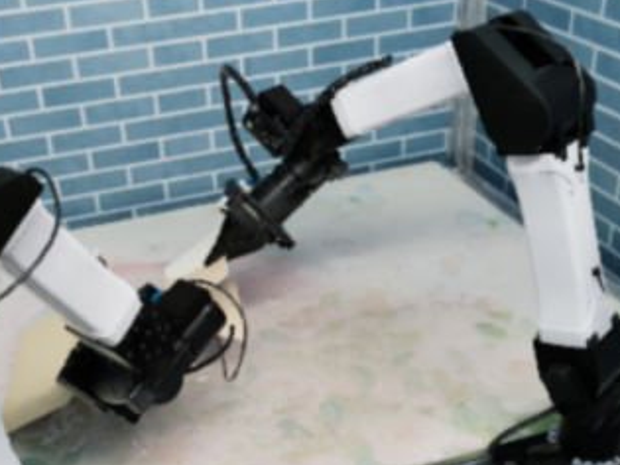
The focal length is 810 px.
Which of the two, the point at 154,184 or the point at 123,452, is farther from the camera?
the point at 154,184

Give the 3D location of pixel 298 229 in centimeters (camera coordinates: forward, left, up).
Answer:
(136.0, 2.1, 0.5)

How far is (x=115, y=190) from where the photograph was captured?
55.30 inches

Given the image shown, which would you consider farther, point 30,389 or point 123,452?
point 30,389

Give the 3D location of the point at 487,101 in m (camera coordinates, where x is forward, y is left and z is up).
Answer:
(0.751, -0.157, 0.117)

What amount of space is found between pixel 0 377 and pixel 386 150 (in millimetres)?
849

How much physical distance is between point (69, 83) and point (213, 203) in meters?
0.328

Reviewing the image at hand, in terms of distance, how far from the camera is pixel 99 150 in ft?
4.464

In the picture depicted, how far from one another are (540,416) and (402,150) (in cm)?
83.0

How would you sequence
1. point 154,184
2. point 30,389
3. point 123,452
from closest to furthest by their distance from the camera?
point 123,452 < point 30,389 < point 154,184

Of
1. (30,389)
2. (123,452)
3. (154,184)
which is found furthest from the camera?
(154,184)

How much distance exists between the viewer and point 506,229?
1.348 m

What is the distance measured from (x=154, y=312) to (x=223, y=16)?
2.432 ft

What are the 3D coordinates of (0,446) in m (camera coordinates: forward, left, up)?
(0.618, 0.245, -0.170)

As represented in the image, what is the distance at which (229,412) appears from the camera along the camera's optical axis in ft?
3.172

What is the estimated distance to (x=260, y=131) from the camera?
3.178 ft

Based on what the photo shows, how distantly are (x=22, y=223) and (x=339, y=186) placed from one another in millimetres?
968

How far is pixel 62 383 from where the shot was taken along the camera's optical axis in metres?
0.835

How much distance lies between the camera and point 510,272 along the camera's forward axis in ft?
4.049

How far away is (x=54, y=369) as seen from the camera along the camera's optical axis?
97.9 cm

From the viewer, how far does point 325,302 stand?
1.171 meters

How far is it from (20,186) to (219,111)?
34.62 inches
